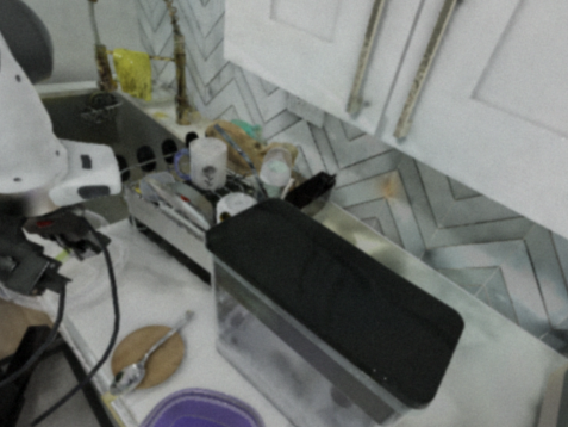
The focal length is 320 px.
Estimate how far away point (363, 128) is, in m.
0.40
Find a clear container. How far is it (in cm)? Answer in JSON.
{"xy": [292, 373], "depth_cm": 39.0}
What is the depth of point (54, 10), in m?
1.01
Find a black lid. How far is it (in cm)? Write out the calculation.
Position in the image: (367, 314)
Edge pixels: (242, 210), (446, 370)
Size in pixels = √((446 - 242)² + (370 - 210)²) = 259 px
Real size ≈ 28.7 cm
Distance = focal length × real size / size in pixels = 320 × 28.7 / 259 = 35.5 cm
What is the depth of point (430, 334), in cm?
32.4
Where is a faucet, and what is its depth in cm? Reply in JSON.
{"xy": [180, 78], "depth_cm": 99.2}
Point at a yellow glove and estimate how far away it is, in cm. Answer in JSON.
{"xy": [131, 68], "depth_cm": 91.8}
